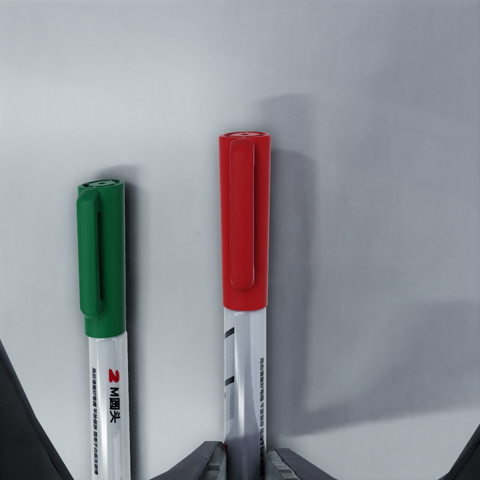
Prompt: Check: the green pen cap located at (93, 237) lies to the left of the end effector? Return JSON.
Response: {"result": true}

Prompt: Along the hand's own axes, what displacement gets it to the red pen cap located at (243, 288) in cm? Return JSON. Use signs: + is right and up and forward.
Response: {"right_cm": -0.1, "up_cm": 4.0, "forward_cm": 0.6}

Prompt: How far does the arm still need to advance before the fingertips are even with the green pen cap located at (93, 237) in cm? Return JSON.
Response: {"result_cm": 2.1}

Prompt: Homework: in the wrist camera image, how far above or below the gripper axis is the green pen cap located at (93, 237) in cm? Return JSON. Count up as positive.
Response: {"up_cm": 4.6}

